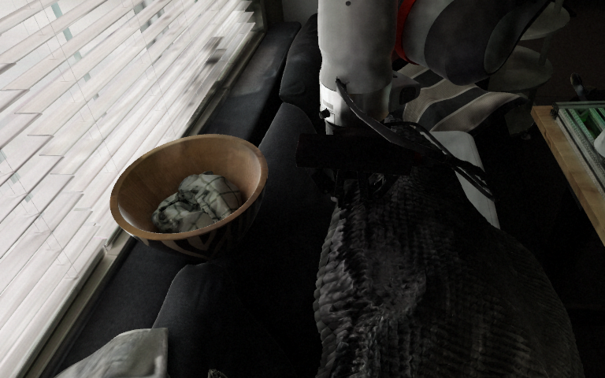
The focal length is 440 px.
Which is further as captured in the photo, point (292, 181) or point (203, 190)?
point (292, 181)

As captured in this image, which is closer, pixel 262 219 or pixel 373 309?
pixel 373 309

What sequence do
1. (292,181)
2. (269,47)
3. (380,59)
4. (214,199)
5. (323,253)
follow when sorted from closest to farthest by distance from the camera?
(380,59) → (323,253) → (214,199) → (292,181) → (269,47)

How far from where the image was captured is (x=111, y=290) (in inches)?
33.83

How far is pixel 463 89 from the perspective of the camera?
1.704m

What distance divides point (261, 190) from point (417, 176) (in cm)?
28.0

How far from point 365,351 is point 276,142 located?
79.2cm

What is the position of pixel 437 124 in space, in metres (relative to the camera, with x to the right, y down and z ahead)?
(0.479, -0.231, 1.549)

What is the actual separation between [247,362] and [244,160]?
40.9cm

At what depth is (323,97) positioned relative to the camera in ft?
1.731

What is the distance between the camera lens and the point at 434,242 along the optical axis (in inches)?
24.23

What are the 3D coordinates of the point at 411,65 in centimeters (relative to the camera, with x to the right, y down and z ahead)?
(42.5, -48.1, 170.1)

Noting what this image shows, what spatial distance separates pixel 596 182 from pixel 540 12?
69.8cm

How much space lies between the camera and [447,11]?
17.41 inches

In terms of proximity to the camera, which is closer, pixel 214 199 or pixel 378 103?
pixel 378 103

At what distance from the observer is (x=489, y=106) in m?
1.608

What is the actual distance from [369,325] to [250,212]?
0.365m

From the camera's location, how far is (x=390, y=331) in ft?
1.624

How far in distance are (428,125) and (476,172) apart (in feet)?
3.883

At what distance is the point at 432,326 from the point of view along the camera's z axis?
51.4 centimetres

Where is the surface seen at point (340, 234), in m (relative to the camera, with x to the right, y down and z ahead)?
(0.054, 0.064, 0.613)

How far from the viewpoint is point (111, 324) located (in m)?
0.801

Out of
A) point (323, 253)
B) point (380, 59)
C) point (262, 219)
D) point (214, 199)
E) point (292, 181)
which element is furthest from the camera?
point (292, 181)
